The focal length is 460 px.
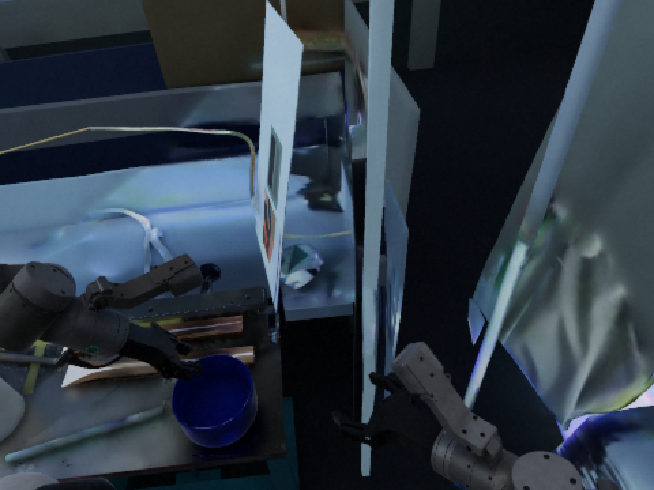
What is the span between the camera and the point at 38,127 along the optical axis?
1.17 metres

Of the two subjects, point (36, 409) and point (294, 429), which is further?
point (294, 429)

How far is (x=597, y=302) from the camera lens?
796 mm

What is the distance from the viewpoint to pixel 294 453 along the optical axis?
4.747ft

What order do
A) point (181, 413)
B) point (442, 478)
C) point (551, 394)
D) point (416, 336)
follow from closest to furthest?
point (181, 413) < point (551, 394) < point (442, 478) < point (416, 336)

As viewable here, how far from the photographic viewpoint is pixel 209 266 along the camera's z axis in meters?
0.88

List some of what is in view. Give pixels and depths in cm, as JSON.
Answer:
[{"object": "blue round container", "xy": [210, 418], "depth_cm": 67.6}, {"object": "long brown strip", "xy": [190, 332], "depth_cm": 78.1}, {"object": "thin rectangular panel", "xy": [273, 198], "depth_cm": 65.9}, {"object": "loose white strip", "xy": [150, 233], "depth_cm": 128.5}, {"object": "long thin rod", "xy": [33, 361], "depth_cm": 75.1}]

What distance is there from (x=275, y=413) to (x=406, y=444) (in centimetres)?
21.2

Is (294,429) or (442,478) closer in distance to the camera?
(442,478)

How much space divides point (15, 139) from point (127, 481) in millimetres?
1080

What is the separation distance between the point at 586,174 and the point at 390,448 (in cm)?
107.3

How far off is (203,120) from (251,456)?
0.90 meters

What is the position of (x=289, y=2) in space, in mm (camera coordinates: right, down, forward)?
(-107, -675, 1264)

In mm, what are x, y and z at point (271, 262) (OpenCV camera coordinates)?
(-87, 26, 699)

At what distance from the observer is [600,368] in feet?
2.65

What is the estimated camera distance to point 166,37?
50.17 inches

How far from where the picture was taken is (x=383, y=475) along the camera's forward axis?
1435 millimetres

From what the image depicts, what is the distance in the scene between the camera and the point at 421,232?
2.24 meters
